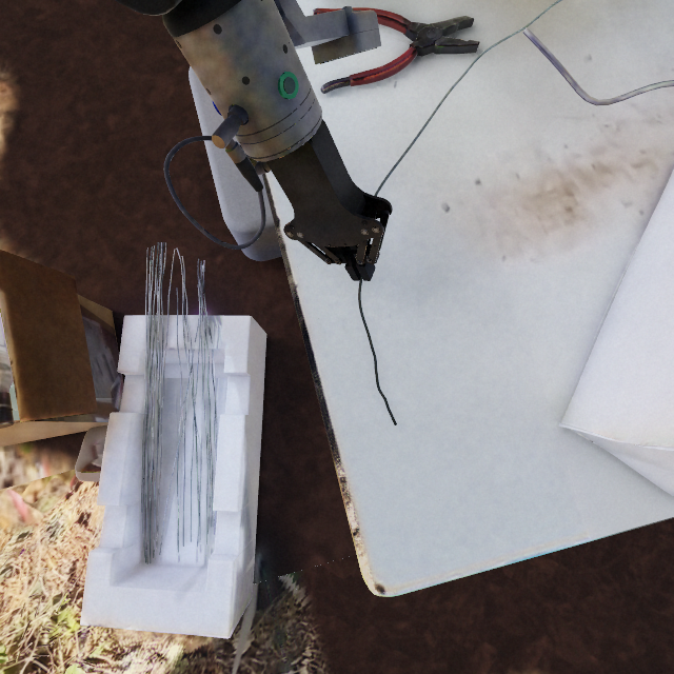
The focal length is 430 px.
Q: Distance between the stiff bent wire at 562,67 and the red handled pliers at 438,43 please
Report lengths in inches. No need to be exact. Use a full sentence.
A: distance from the stiff bent wire at 562,67 to the red handled pliers at 438,43 is roughly 12 inches
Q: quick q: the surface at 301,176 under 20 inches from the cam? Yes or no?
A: Yes
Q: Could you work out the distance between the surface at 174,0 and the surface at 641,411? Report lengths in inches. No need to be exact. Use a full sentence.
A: The surface at 174,0 and the surface at 641,411 are 15 inches apart.
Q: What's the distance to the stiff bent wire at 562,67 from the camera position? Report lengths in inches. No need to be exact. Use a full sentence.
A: The distance from the camera to the stiff bent wire at 562,67 comes out to 10 inches.
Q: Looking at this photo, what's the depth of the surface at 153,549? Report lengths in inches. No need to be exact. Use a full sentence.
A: Measured from the camera, the surface at 153,549 is 40 inches away.
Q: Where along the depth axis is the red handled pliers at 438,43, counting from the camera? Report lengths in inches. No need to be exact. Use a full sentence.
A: From where the picture was taken, the red handled pliers at 438,43 are about 19 inches away.
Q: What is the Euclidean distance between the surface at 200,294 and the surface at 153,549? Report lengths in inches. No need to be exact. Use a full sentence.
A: A string stretched from the surface at 200,294 to the surface at 153,549 would measure 24 inches.
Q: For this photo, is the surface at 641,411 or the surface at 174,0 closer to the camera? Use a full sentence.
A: From the camera's viewpoint, the closer of the surface at 641,411 and the surface at 174,0 is the surface at 174,0.
